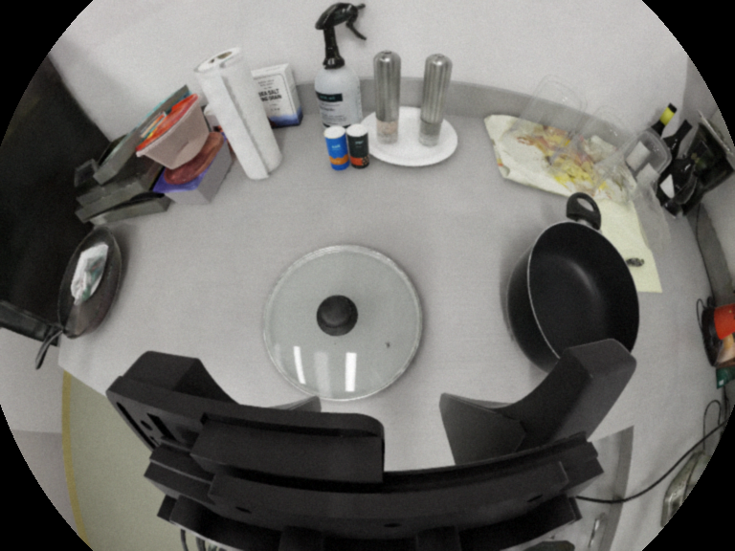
[request] the glass lid seen at (x=345, y=303) broader than 99 mm
Reply YES or NO.
[reply] YES
[request] In this picture, how far from the camera is the mill seen at (x=430, y=134), in millimetres? Just the number.
[reply] 505
[request] How far is the black pot seen at (x=551, y=307) to the glass lid seen at (x=345, y=303), in millimetres? Just the number.
[reply] 352
[request] How far does the camera sit from the spray bottle seen at (x=339, y=95), in millimetres? Just the number.
[reply] 472
